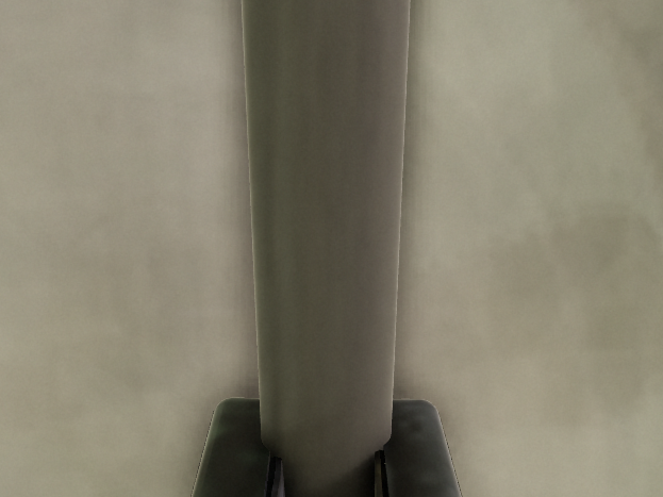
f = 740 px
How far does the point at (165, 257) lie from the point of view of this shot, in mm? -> 86 mm.
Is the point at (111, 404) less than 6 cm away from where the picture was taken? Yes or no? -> No.
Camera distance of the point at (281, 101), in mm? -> 60 mm.
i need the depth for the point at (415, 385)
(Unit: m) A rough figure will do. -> 0.09 m.
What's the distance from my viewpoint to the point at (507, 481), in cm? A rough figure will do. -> 10 cm.
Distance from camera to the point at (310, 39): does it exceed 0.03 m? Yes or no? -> Yes.
